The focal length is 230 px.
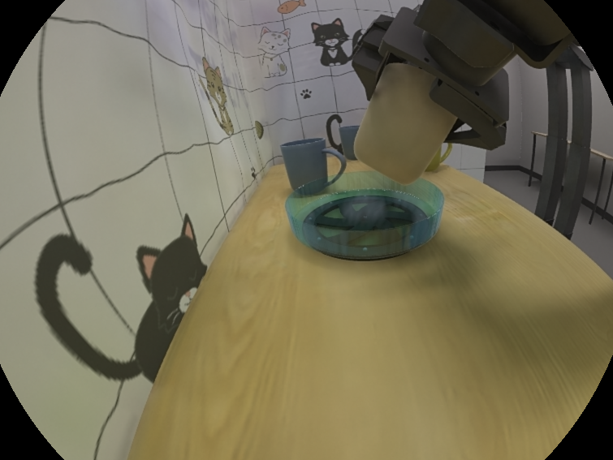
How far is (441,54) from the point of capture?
94 mm

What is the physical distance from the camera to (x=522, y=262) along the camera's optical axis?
172 millimetres

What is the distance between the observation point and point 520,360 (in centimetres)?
9.3

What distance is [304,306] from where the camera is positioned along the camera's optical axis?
19.3 centimetres

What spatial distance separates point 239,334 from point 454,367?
0.548 ft

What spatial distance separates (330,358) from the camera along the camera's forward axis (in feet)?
0.47

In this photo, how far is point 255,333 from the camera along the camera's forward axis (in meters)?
0.17

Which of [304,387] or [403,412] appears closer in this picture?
[403,412]

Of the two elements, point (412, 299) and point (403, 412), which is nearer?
point (403, 412)

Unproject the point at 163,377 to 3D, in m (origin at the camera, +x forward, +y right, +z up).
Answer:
(0.132, -0.115, -0.119)

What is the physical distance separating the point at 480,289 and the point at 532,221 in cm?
20.6

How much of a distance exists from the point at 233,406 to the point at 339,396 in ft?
0.23

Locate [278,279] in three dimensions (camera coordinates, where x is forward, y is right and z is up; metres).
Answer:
(0.231, -0.028, -0.051)

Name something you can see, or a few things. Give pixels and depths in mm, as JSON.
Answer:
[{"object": "blue mug", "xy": [299, 164], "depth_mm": 397}, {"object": "round green dish", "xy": [340, 208], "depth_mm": 327}, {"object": "beige mug", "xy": [408, 126], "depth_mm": 163}]

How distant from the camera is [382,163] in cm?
18.5

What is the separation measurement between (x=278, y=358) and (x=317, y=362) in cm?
2.9

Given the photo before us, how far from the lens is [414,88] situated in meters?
0.15

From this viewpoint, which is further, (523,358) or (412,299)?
(412,299)
